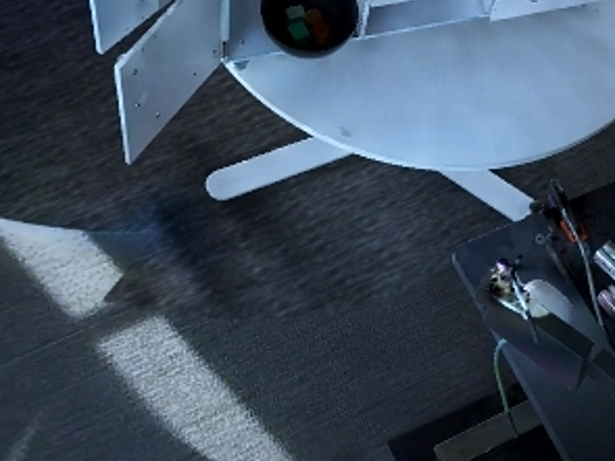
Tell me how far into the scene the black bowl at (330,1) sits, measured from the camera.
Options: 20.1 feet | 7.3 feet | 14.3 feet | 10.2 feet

7.3 feet

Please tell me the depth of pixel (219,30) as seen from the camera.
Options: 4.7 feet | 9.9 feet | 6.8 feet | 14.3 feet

6.8 feet

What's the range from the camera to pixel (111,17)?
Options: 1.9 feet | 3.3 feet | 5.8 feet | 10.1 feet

5.8 feet

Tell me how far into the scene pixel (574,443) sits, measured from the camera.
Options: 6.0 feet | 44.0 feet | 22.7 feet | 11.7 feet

6.0 feet

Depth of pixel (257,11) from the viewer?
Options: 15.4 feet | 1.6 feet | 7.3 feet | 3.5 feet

7.3 feet

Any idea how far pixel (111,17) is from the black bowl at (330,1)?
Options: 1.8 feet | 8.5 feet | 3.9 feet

1.8 feet

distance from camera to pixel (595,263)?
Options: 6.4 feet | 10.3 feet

6.4 feet

